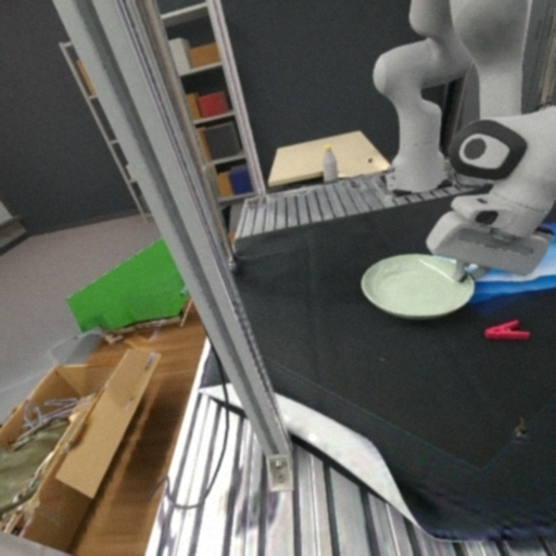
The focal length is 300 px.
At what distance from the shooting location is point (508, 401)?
0.41 metres

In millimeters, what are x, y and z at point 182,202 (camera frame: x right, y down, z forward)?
(-63, -50, 201)

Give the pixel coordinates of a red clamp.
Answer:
(489,332)

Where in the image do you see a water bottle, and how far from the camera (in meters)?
(331, 160), 1.299 meters

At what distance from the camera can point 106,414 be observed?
1159 mm

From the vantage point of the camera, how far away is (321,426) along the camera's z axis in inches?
15.59

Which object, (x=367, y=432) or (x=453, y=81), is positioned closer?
(x=367, y=432)

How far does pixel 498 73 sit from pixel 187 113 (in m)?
0.58

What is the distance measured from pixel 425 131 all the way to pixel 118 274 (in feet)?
5.04

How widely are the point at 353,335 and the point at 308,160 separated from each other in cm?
147.5

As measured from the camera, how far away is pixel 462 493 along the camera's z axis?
33.5 centimetres

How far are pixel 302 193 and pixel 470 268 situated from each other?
0.75 m

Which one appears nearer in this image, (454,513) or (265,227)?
(454,513)

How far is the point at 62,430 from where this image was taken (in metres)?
1.25

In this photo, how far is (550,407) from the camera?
0.39 meters

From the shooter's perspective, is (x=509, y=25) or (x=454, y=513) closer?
(x=454, y=513)

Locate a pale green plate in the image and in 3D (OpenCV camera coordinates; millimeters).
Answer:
(433, 294), at (306, 33, 597)

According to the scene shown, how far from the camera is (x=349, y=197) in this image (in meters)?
1.11

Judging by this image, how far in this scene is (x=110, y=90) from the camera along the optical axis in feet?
0.55

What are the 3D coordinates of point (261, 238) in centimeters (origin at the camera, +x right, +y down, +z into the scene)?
(-5.4, -12.7, 97.6)
